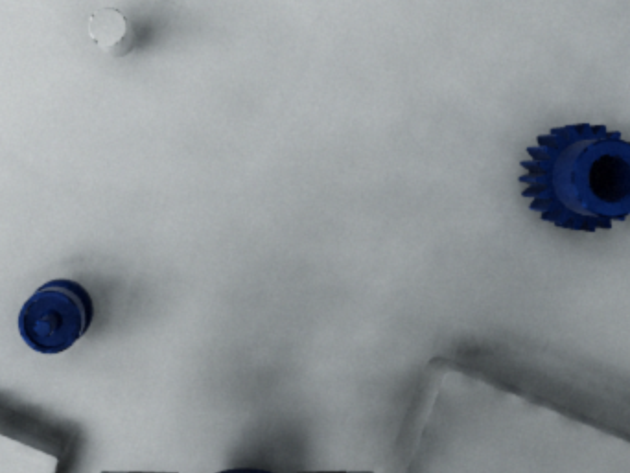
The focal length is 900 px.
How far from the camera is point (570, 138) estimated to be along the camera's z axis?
189mm

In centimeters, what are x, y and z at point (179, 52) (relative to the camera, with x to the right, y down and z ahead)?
(-2.9, -4.0, 18.8)

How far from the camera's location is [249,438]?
0.197 meters

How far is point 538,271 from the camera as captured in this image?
0.201 meters

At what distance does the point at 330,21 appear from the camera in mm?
192

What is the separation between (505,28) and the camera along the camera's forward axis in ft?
0.643

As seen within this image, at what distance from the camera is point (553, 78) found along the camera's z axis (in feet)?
0.650

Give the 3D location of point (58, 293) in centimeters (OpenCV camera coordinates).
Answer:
(-5.1, 1.1, 17.5)

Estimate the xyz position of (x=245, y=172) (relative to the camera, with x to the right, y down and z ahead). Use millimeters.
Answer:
(-15, -14, 192)

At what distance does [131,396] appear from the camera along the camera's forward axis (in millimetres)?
193

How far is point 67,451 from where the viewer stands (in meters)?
0.193

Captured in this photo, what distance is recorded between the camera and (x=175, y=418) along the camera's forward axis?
0.195 m

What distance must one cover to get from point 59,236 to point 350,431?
0.075 m

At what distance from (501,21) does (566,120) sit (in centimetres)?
2.5
